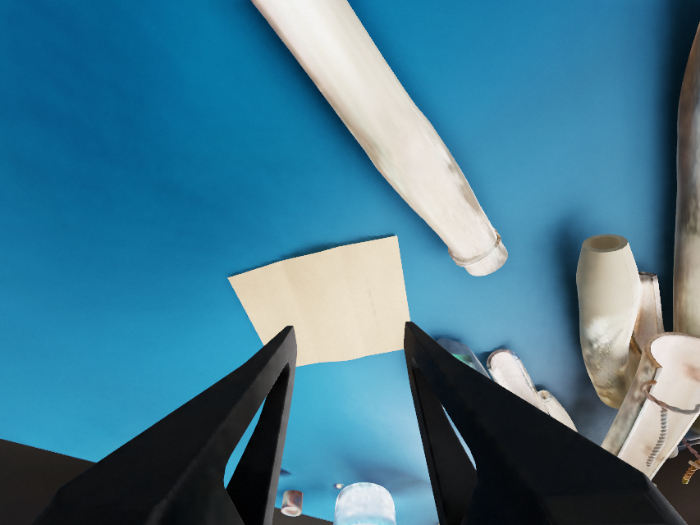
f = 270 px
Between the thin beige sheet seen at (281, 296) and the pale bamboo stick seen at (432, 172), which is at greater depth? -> the thin beige sheet
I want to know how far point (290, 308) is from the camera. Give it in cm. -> 16.4 cm
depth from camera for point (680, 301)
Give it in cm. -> 15.0 cm
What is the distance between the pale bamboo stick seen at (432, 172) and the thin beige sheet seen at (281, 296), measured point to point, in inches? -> 4.2 in
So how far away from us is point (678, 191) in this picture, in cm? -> 12.6 cm
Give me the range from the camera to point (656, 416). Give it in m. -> 0.182 m
